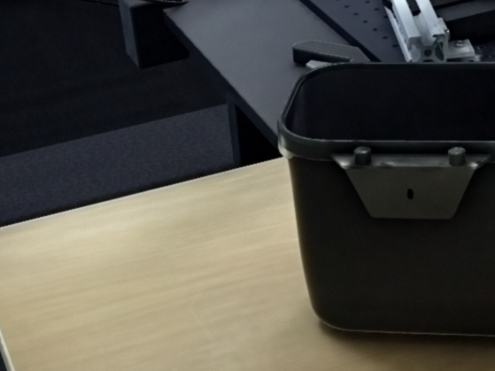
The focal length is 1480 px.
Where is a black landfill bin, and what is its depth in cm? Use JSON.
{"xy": [419, 205], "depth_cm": 96.0}
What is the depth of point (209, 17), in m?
1.713
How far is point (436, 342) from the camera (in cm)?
104.6
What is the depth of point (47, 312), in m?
1.129
